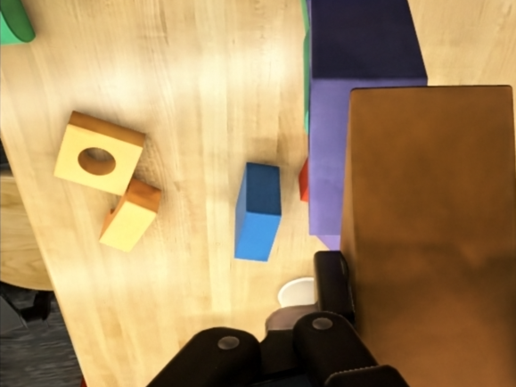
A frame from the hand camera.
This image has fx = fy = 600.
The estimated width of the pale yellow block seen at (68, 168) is 0.075 m.
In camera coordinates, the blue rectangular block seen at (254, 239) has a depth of 0.633 m.
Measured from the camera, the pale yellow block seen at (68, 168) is 0.624 m away.
